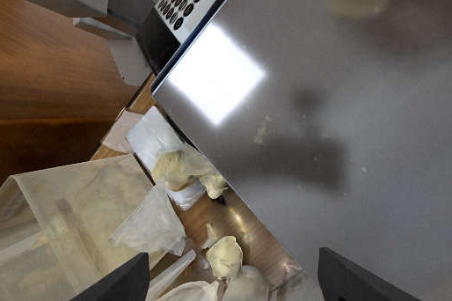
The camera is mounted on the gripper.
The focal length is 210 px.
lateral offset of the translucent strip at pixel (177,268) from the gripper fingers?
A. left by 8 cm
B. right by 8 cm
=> A
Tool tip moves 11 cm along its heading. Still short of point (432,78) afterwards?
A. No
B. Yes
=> A
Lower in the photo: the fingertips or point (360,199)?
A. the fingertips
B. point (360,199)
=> A
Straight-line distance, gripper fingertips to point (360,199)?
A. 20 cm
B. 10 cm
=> B
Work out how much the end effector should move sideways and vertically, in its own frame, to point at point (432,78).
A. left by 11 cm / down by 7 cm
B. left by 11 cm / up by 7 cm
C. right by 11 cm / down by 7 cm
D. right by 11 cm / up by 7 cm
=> D
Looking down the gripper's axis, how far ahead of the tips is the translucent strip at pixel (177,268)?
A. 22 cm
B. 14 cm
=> A
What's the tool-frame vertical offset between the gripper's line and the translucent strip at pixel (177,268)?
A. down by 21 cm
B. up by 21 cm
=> A
